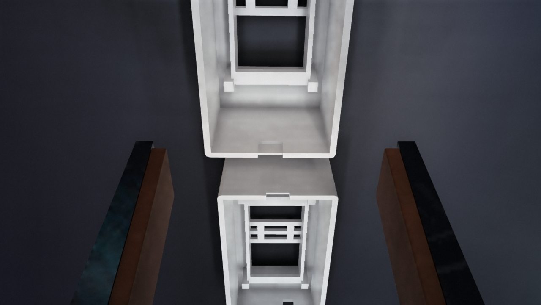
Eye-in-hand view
### what is distance of the spot at (151, 125) to the camera
Reply in plain English.
That's 16.5cm.

### How far is the spot at (395, 210) located from the spot at (80, 284)? Reply in plain English.
About 5.9cm apart.

### At what distance from the camera does the spot at (520, 241) appear? Reply in plain English.
I'd estimate 20.2cm.

### Along the viewing direction, how far away is the white open housing at (261, 117)? Reply in plain English.
I'd say 15.4cm.

### The spot at (345, 28) is how far from the camera? Reply in plain English.
Somewhere near 11.9cm.

### From the camera, how far is the spot at (80, 284)? Reply in plain English.
It's about 8.4cm away.

### Looking at this photo, is the spot at (395, 210) or the spot at (312, 108) farther from where the picture was taken? Reply in plain English.
Probably the spot at (312, 108).

### What's the distance to the spot at (512, 33) from the camera position? Reply in plain English.
14.5cm from the camera.

